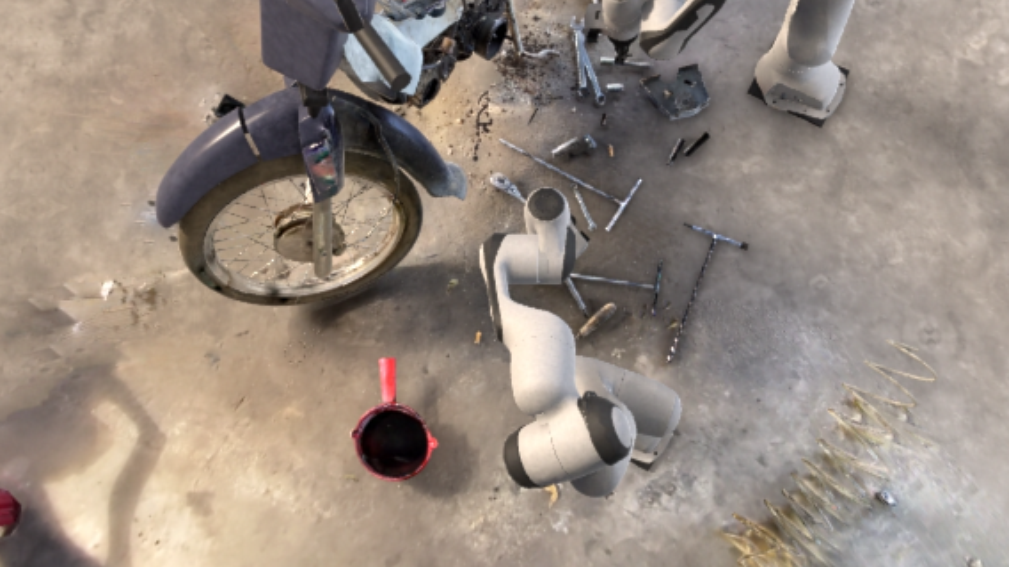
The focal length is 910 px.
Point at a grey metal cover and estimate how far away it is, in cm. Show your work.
Location: (652, 91)
Opposite edges: (650, 102), (704, 84)
Apparent size = sqrt((704 - 650)^2 + (102 - 84)^2) = 57 px
Real size ≈ 15.2 cm
Depth = focal length * real size / apparent size = 910 * 15.2 / 57 = 242.7 cm
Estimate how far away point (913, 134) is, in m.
2.249
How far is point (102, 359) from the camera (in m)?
2.227
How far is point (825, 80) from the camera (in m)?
2.206
